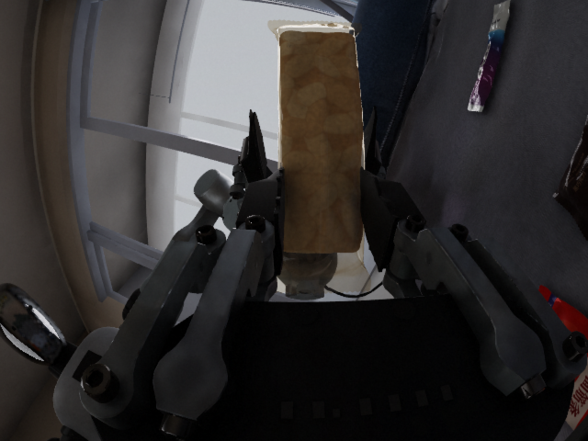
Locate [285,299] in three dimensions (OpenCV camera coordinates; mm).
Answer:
(-61, 551, 1866)

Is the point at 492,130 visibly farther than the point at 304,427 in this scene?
Yes

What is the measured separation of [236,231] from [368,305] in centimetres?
3.2

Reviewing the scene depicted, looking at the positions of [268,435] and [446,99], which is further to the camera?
[446,99]

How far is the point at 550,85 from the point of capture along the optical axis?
14.3 centimetres

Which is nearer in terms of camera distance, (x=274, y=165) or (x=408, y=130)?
(x=408, y=130)

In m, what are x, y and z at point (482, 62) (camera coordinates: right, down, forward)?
(0.232, -0.194, 0.241)

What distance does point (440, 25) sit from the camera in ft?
1.259

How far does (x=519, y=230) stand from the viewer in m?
0.172

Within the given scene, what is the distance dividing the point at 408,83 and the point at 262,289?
0.555 m

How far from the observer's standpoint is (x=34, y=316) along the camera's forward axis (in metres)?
0.358

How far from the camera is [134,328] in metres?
0.037

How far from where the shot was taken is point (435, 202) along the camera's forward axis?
34.3 cm

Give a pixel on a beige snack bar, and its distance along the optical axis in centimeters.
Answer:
[311, 161], 11.3 centimeters

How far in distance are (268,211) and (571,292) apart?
19.0cm

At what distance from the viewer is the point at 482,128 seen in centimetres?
25.7

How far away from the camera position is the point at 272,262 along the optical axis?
3.02 inches

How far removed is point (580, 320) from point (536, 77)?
219 mm
